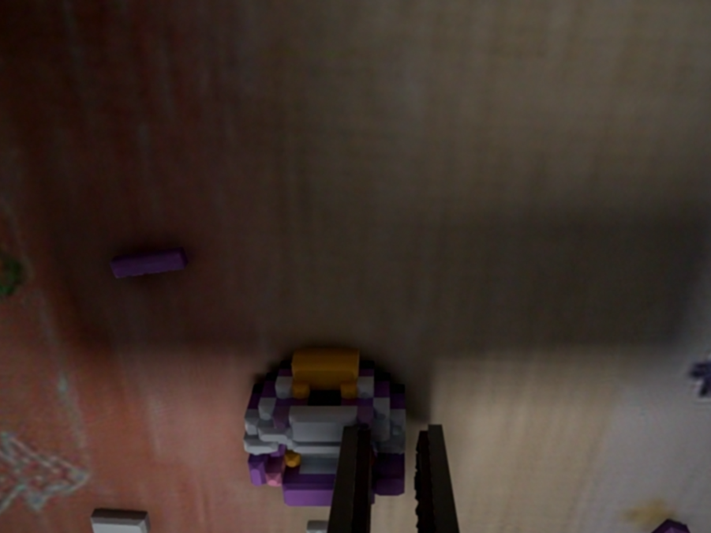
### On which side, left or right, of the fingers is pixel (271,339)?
Left.

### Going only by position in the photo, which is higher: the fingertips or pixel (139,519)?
The fingertips.

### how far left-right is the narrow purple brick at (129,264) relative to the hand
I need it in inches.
Left: 2.3in.

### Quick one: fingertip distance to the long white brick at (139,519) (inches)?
Approximately 3.6in.

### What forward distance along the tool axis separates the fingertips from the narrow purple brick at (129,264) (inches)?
Approximately 0.5in.

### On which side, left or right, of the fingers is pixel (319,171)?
Left.

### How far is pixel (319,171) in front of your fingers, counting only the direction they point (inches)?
Approximately 0.7in.

